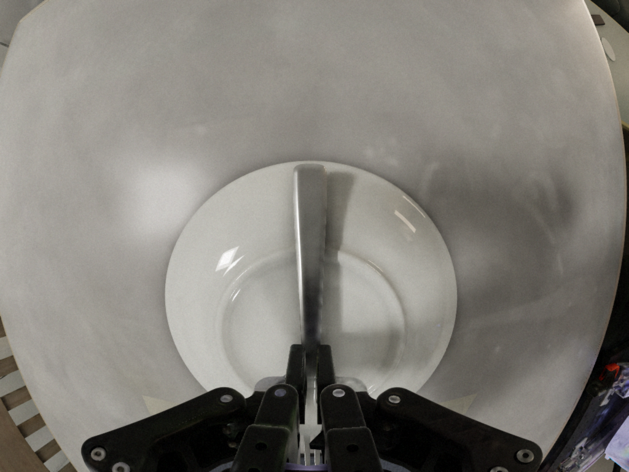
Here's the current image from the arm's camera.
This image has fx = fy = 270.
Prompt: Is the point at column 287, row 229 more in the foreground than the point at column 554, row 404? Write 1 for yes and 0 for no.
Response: 1

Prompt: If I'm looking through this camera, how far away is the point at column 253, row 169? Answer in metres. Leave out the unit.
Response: 0.155

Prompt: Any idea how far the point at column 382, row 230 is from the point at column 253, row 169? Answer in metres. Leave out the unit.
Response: 0.081

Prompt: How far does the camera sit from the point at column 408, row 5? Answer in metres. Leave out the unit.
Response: 0.138

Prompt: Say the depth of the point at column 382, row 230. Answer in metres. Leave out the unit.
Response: 0.140

